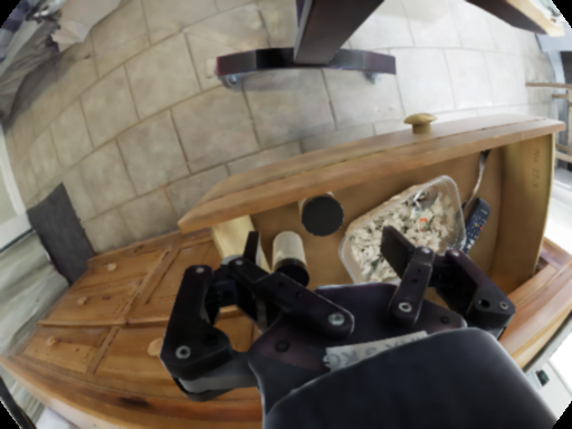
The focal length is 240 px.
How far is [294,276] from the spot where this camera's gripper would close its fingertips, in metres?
0.11

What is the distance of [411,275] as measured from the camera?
0.288ft

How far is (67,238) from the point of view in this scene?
1001 mm

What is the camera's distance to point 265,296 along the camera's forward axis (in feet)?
0.29

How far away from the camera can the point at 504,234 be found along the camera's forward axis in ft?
1.10

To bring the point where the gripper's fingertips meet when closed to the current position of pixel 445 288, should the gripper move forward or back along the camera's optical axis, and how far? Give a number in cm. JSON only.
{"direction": "back", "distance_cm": 5.8}

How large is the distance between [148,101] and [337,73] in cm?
77.8

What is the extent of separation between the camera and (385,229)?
0.497ft

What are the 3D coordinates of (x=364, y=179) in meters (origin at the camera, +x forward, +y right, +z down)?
(0.179, 0.063, -0.028)

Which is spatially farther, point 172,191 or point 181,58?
point 172,191

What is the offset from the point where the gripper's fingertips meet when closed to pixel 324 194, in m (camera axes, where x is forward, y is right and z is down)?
(0.063, 0.014, -0.034)

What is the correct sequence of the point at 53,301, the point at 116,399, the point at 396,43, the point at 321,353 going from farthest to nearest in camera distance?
the point at 53,301 → the point at 396,43 → the point at 116,399 → the point at 321,353

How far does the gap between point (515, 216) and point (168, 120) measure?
1126 mm

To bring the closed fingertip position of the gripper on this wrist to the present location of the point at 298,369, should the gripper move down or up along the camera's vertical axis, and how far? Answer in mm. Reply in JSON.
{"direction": "down", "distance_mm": 30}

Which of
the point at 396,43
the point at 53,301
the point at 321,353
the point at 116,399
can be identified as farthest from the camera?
the point at 53,301

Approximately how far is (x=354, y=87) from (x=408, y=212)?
71.9 cm

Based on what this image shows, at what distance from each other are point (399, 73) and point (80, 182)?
62.98 inches

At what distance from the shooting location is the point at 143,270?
71.9cm

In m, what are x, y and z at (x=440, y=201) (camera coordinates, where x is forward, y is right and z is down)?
(0.287, 0.222, -0.018)

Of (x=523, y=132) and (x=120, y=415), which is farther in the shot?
(x=120, y=415)

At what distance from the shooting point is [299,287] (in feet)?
0.28

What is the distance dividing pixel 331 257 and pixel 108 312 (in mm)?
654

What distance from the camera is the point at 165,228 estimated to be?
1005mm

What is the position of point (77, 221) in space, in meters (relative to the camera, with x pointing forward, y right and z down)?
(0.963, -1.180, 0.041)

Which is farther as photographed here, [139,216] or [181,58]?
[139,216]

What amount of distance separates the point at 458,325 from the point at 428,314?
0.044ft

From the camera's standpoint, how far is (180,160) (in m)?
0.89
